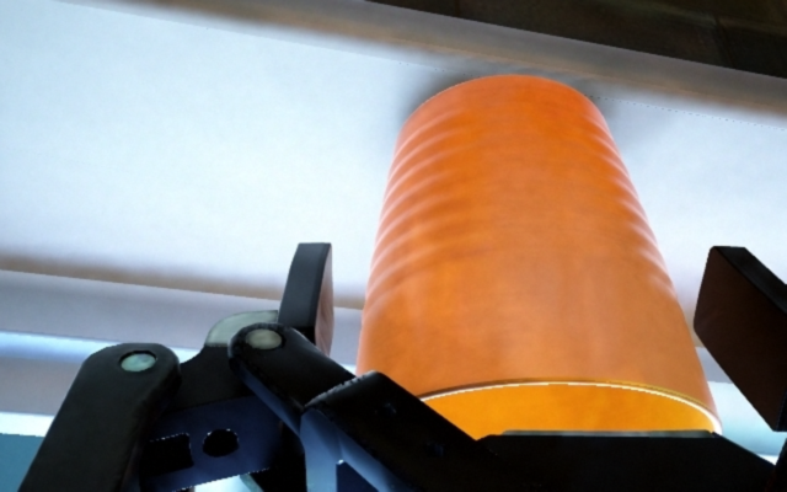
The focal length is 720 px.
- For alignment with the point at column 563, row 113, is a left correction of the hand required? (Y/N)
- N.
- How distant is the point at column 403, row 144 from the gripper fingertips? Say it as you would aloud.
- Thirty-eight millimetres.
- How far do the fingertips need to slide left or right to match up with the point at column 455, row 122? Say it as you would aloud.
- Thirteen millimetres to the left.
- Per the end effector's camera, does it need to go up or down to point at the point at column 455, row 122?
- Up.
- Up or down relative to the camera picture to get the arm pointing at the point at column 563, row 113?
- Up.
